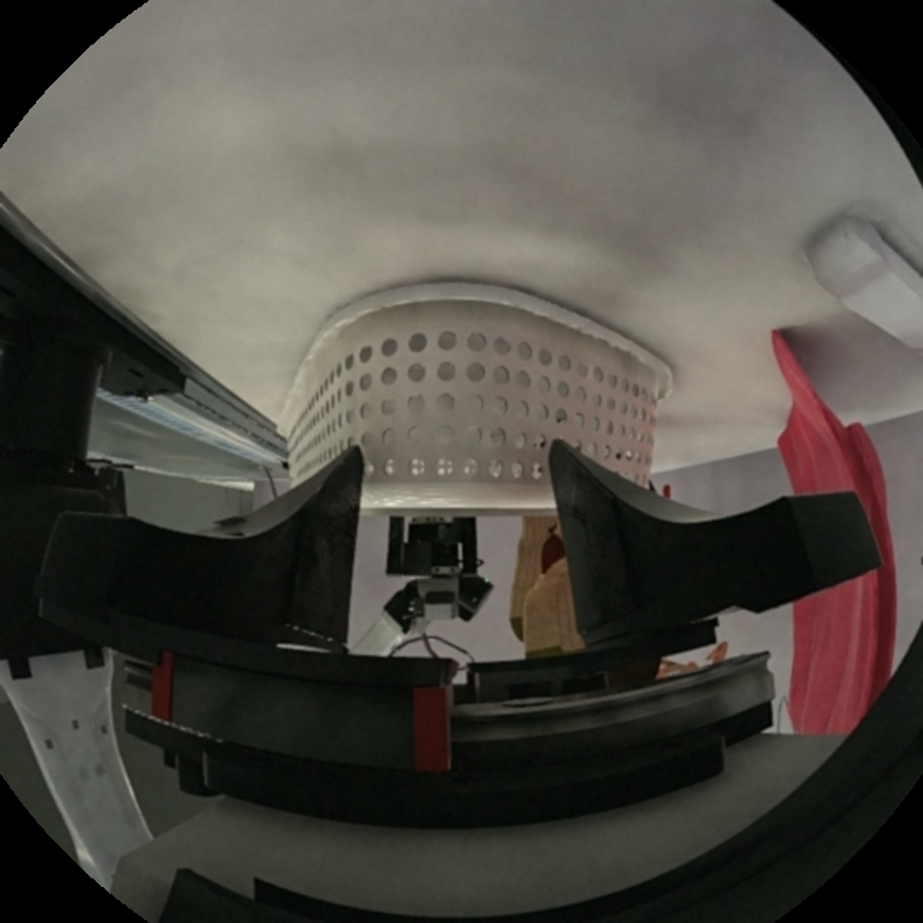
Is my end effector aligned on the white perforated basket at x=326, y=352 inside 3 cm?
No.
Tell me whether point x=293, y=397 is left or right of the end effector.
Left.
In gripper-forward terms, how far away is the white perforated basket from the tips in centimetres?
7 cm.
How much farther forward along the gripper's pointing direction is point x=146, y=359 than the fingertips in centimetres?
6 cm.
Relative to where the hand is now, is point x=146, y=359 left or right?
Left.
